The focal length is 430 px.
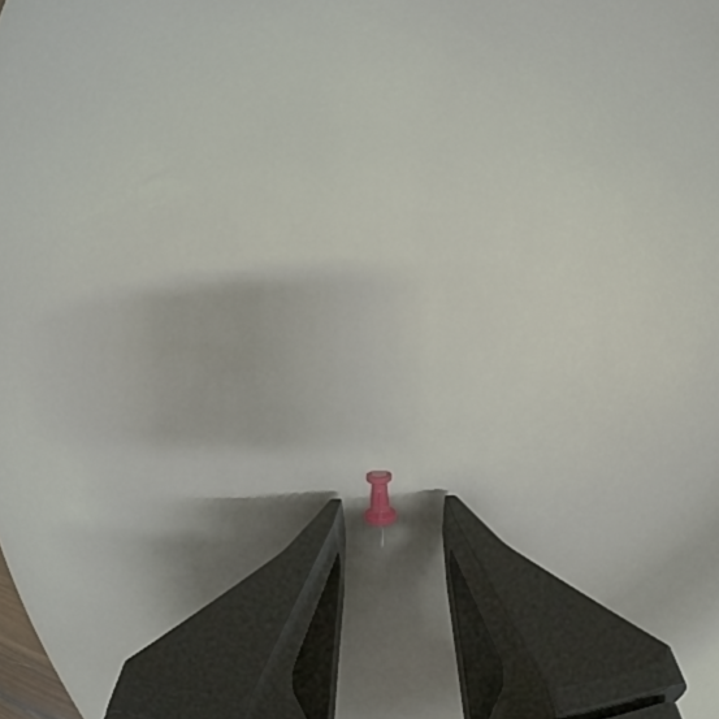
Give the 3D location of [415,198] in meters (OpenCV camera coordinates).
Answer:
(0.013, -0.040, 0.103)

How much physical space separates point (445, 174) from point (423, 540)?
10.0cm

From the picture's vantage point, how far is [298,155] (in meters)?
0.103

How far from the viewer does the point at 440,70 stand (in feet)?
0.316

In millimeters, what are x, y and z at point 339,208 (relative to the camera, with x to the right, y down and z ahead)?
(-5, -38, 104)

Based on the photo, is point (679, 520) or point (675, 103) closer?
point (675, 103)

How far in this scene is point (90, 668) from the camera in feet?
0.464

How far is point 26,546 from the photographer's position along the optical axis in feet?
0.431

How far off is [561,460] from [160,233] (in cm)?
12.8

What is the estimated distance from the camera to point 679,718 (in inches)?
1.04

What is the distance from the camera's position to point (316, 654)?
0.082 m

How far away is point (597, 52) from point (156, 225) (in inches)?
5.25

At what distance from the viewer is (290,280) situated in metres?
0.108

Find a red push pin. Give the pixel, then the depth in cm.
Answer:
[380, 516], 10.9 cm

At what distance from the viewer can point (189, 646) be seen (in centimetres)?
4.5

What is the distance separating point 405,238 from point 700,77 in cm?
11.5
